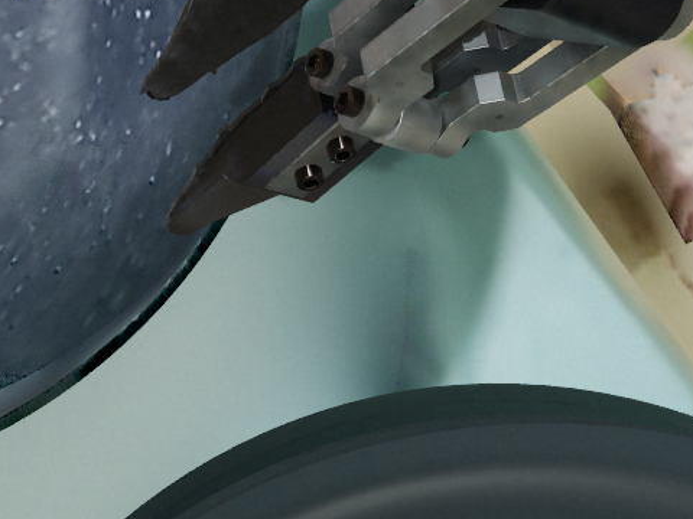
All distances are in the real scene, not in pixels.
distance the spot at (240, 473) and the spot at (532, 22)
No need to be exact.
From the spot at (240, 473) to the spot at (532, 22) it is 19 centimetres.
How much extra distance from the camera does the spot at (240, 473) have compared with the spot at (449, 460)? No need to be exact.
From the viewpoint, the spot at (240, 473) is farther than the spot at (449, 460) by approximately 5 centimetres.
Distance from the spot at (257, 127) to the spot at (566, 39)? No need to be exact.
A straight line from the spot at (566, 39) to the spot at (257, 127) would be 6 centimetres long.
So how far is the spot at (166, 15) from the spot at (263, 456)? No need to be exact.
Straight-line distance, the spot at (166, 15) to the spot at (263, 456): 16 centimetres.
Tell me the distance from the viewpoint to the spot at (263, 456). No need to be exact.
The estimated depth of the spot at (263, 456) from the camera is 39 centimetres.
